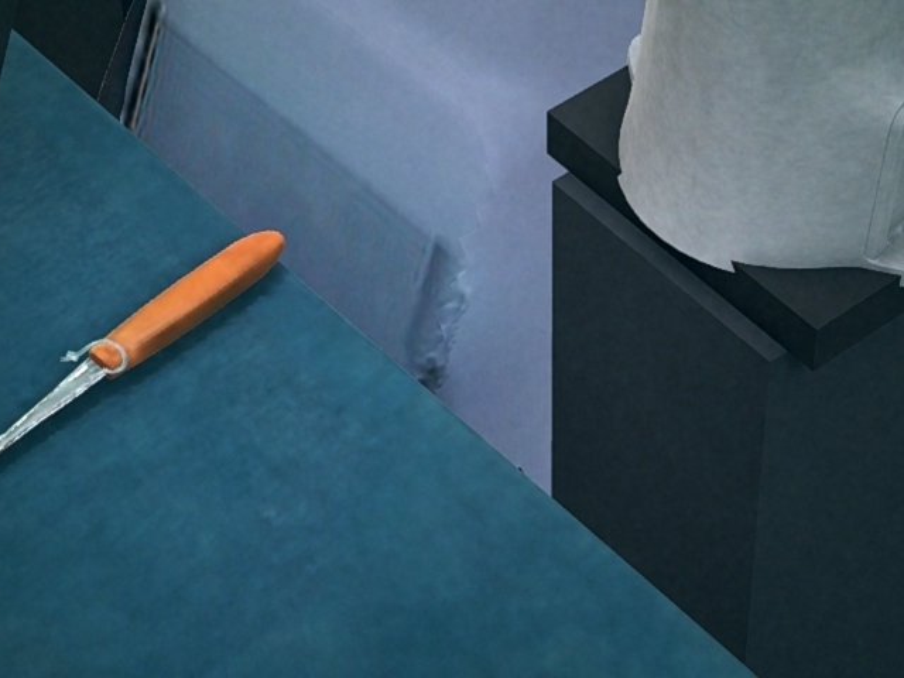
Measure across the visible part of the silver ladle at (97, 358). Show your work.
Real size ≈ 1.7 cm
Edge pixels: (88, 344), (112, 379)
Apparent size = √((112 - 88)² + (379 - 344)²) = 42 px
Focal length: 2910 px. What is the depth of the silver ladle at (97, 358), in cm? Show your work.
Distance = focal length · real size / apparent size = 2910 · 1.7 / 42 = 117.8 cm
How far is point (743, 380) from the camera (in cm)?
122.8
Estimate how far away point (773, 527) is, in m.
1.293
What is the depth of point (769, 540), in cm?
129.8
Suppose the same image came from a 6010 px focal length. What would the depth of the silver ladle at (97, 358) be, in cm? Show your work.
Distance = focal length · real size / apparent size = 6010 · 1.7 / 42 = 243.3 cm
